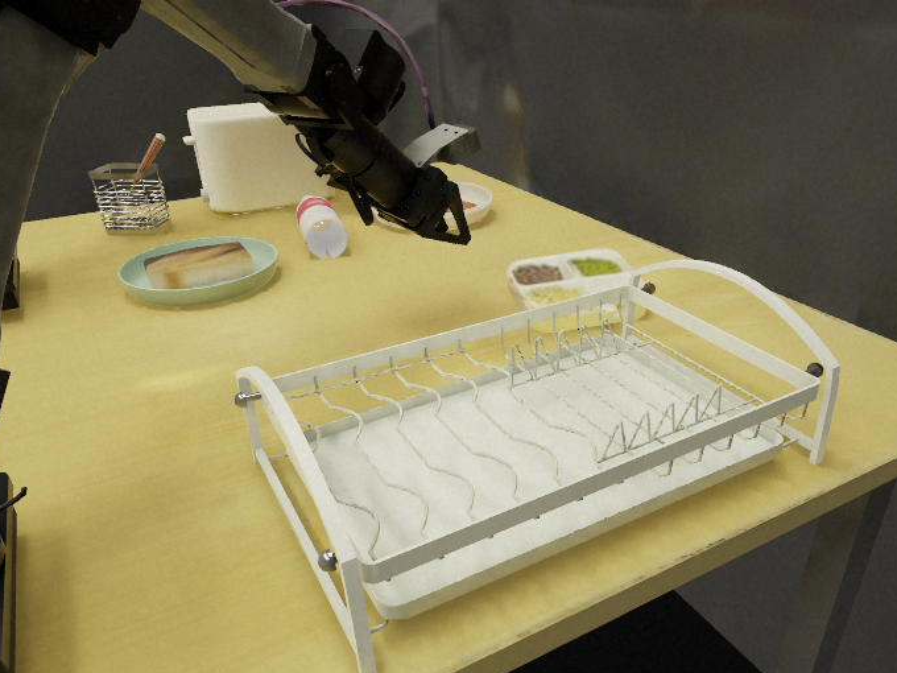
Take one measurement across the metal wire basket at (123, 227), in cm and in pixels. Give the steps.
Physical size: about 13.0 cm
Edges: (121, 162), (140, 236)
Apparent size = sqrt((140 - 121)^2 + (236 - 162)^2) = 76 px
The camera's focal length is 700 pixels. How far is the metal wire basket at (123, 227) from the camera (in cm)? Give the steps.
Distance = focal length * physical size / apparent size = 700 * 13.0 / 76 = 119.7 cm
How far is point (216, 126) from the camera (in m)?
1.139
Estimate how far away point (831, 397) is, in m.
0.561
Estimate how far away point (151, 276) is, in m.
0.906
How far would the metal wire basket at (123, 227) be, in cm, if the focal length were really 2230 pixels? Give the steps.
Distance = focal length * physical size / apparent size = 2230 * 13.0 / 76 = 381.4 cm
